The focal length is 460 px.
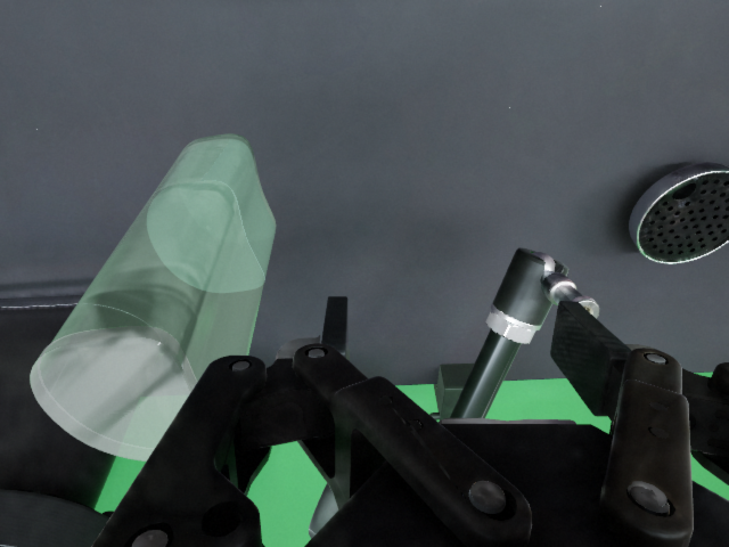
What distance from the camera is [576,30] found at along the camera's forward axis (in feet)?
1.019

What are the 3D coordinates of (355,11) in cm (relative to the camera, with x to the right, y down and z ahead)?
(-0.6, -17.2, 30.0)

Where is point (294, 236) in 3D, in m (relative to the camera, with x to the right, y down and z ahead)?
(-0.064, -0.034, 0.414)

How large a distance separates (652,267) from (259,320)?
399 millimetres

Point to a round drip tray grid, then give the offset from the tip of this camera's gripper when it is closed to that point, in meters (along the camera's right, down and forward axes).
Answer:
(704, 231), offset (0.253, -0.049, 0.210)

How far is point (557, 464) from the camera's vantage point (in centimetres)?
8.4

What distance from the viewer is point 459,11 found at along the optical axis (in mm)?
302

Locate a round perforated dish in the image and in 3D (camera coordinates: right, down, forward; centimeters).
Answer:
[663,187], at (23.3, -6.7, 35.5)

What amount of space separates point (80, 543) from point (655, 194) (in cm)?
47.9

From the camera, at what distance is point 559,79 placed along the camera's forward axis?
331mm

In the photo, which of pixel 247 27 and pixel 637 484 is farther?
pixel 247 27

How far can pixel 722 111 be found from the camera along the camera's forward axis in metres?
0.350

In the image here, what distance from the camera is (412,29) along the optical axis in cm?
30.8

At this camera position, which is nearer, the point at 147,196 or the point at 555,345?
the point at 555,345

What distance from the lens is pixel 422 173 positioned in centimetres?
37.7

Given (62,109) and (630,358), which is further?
(62,109)

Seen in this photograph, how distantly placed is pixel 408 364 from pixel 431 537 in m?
0.471

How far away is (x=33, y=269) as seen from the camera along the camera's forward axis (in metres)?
0.430

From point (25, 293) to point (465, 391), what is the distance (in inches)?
16.98

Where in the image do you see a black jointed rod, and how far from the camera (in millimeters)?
(531, 305), 261 millimeters
